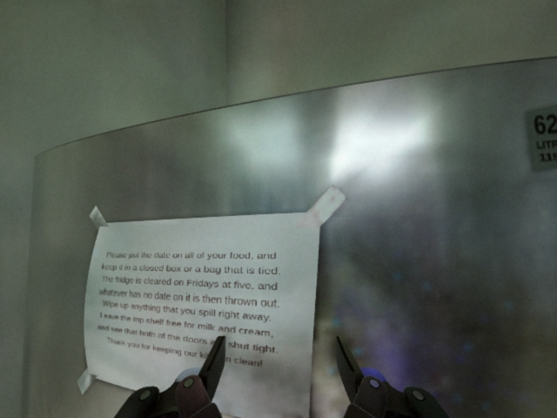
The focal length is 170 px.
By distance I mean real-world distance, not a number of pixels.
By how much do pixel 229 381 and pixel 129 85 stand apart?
85.4cm

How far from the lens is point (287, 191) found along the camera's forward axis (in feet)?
0.547

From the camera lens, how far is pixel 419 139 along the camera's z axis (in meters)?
0.147

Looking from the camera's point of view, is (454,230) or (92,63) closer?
(454,230)

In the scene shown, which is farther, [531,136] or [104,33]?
[104,33]

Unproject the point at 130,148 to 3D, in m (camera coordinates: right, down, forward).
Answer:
(-0.189, -0.077, 0.220)

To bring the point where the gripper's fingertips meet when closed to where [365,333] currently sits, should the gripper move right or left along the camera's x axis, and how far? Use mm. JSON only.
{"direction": "right", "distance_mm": 72}

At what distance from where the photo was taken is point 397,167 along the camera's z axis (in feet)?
0.488

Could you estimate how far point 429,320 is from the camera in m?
0.139

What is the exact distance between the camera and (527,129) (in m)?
0.136

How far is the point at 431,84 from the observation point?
0.485 ft

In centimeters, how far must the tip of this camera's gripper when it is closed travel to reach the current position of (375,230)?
12.3

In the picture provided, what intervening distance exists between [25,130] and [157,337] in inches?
22.21

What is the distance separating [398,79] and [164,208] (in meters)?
0.268

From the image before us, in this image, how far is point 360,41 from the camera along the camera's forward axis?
0.967m

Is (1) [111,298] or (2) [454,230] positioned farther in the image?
(1) [111,298]

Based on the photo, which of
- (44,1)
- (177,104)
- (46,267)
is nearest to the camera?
(46,267)

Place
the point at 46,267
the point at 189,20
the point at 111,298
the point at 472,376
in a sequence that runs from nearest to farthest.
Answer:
1. the point at 472,376
2. the point at 111,298
3. the point at 46,267
4. the point at 189,20

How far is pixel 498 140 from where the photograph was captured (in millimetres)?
138

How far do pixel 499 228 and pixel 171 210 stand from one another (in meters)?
0.301

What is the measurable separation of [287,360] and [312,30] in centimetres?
152.4

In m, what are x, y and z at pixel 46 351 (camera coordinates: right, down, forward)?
(-0.342, 0.210, 0.255)

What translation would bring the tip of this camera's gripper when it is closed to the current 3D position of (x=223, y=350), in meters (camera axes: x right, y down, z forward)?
(-0.043, -0.005, -0.020)

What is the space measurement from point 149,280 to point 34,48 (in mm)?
646

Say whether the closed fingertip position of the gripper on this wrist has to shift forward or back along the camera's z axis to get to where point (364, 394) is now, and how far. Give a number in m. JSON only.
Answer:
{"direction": "back", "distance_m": 0.062}

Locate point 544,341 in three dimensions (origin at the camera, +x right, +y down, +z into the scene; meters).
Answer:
(0.196, 0.098, 0.127)

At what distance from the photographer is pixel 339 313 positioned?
5.96 inches
